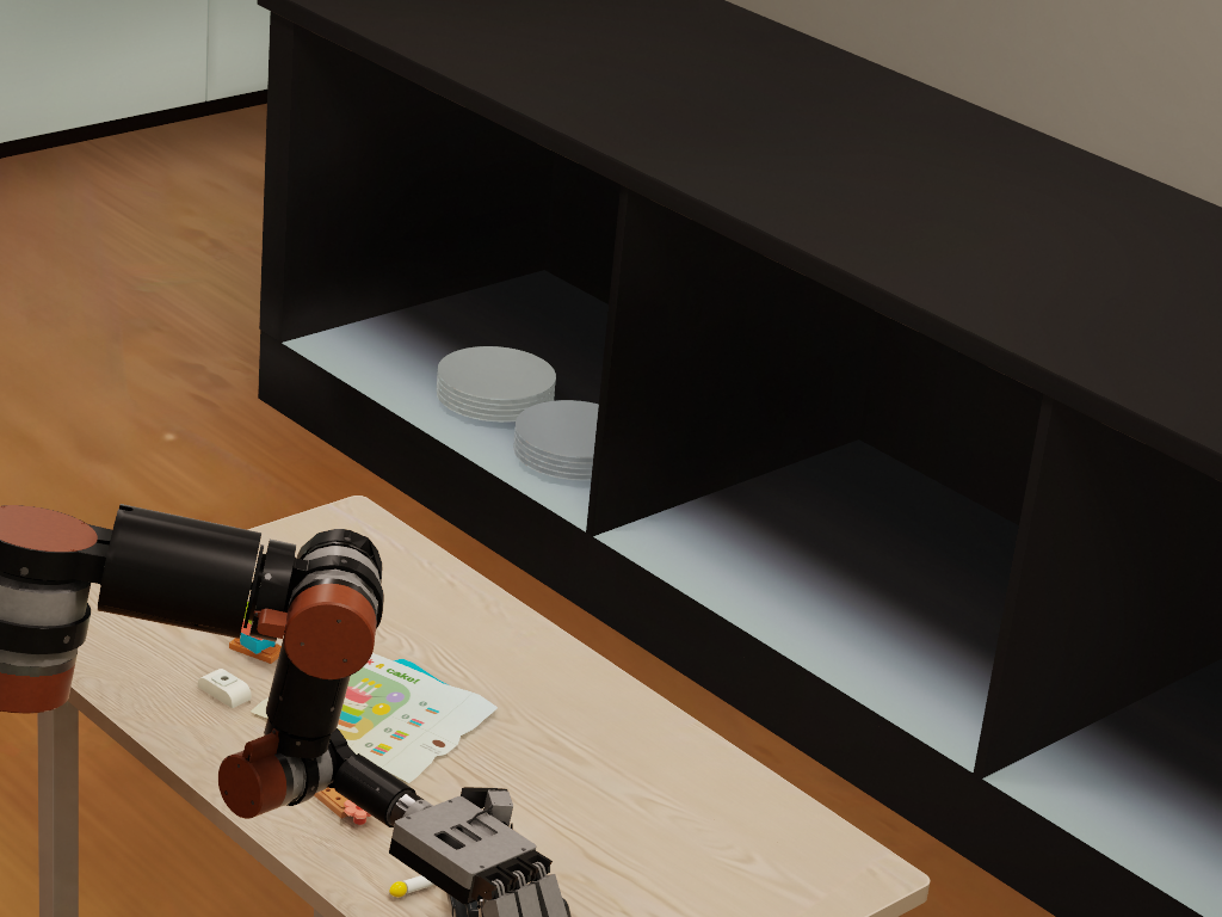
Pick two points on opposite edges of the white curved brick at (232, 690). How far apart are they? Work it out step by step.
True size: about 6.1 cm
Edges: (206, 675), (247, 700)
Apparent size = sqrt((247 - 206)^2 + (700 - 675)^2) = 48 px
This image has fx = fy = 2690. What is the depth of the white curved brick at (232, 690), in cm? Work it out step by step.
Depth = focal length * true size / apparent size = 2690 * 6.1 / 48 = 341.9 cm
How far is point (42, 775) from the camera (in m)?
3.563
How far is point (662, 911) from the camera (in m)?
3.015
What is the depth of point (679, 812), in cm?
318.8
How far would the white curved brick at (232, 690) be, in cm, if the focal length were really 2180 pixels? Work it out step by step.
Depth = focal length * true size / apparent size = 2180 * 6.1 / 48 = 277.0 cm
